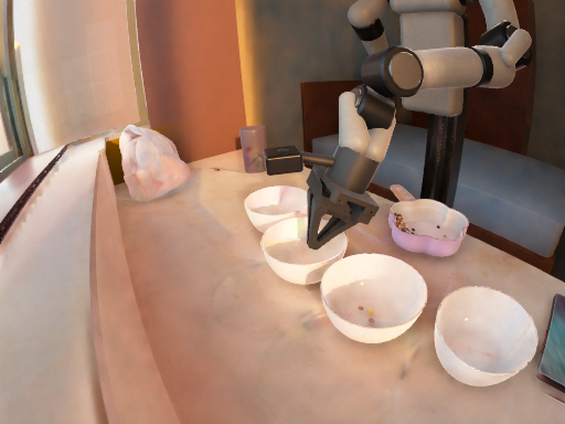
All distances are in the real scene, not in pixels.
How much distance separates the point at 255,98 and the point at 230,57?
1.08 metres

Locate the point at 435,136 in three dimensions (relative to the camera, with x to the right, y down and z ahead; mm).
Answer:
(483, -239, 782)

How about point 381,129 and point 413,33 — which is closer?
point 381,129

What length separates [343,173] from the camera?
324 mm

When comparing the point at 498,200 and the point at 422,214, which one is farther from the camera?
the point at 498,200

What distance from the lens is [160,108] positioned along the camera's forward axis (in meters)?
0.83

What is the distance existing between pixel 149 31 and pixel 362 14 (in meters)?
0.65

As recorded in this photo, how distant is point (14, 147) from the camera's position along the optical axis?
0.56 m

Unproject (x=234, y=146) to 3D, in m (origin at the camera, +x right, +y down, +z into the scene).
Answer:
(-0.181, -0.247, 1.035)

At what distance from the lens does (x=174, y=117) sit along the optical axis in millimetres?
868

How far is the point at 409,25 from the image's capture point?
585 millimetres

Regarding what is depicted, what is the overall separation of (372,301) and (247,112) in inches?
73.07

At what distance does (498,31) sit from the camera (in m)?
0.30

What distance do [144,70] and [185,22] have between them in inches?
8.43

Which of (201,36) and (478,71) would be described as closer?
(478,71)

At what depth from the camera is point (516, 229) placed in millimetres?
1066

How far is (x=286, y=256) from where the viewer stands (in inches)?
16.78
